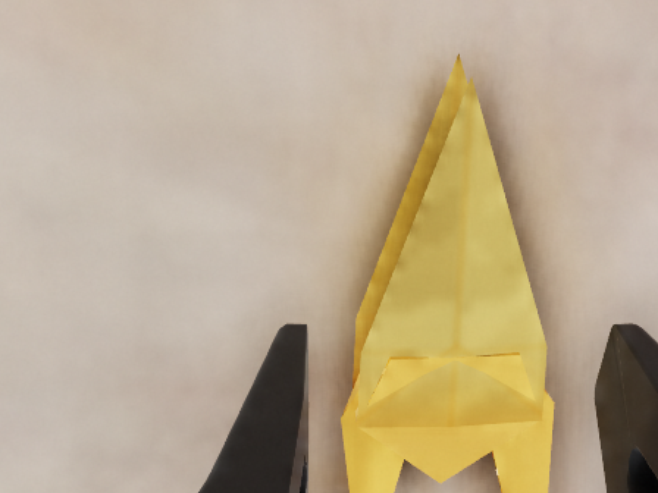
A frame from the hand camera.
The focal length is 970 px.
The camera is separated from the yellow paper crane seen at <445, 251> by thirteen centimetres.
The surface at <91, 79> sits thirteen centimetres from the camera.
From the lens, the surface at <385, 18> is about twelve centimetres away.
